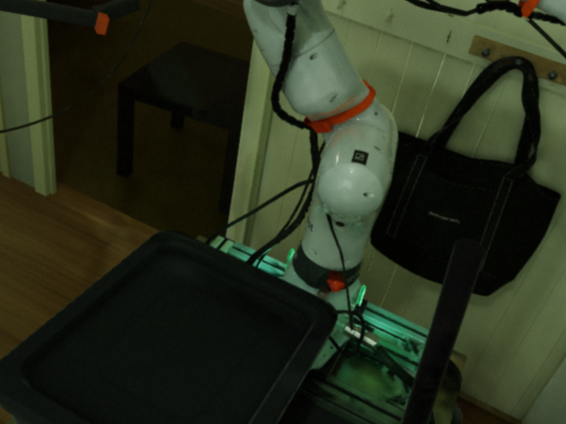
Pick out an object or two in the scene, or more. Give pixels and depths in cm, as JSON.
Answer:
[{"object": "black bag", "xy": [439, 178], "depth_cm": 157.2}, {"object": "black lidded bin", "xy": [172, 350], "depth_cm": 85.9}]

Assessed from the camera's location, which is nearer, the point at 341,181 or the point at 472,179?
the point at 341,181

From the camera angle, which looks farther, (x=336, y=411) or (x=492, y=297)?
(x=492, y=297)

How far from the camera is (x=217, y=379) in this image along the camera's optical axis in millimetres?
833

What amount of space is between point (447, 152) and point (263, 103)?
0.56 metres

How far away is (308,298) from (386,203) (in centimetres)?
72.8

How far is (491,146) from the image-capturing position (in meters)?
1.52

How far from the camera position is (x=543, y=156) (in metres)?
1.48

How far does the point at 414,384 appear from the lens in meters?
0.80

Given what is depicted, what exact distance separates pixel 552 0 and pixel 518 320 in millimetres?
1260

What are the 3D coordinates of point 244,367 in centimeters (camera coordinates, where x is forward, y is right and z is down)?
(86.0, -5.4, 22.0)

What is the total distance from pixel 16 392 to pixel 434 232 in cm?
112.3

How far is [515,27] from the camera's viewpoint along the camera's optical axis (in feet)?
4.43

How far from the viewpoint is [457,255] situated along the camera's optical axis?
66.3 centimetres

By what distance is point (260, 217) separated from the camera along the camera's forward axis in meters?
2.02

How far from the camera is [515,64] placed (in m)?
1.32

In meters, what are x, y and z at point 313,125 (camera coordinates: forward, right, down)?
(0.925, 0.049, -0.136)

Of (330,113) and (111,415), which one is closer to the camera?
(111,415)
